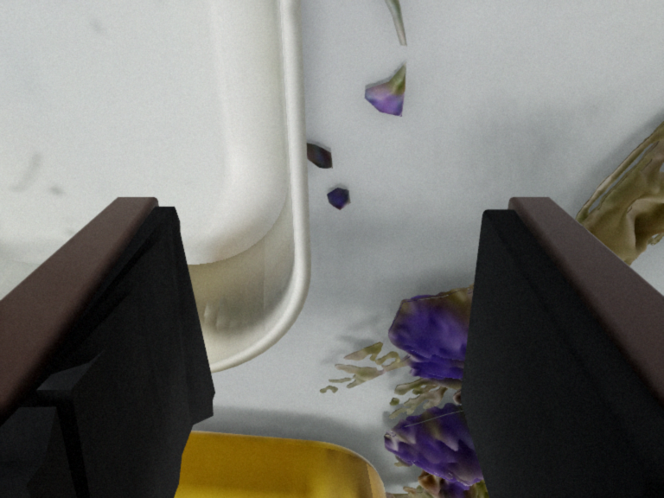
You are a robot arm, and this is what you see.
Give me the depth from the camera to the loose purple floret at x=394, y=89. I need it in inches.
Approx. 7.5 inches.
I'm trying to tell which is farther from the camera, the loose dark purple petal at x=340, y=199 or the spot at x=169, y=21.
The loose dark purple petal at x=340, y=199.
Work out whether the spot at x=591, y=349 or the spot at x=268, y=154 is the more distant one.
The spot at x=268, y=154.
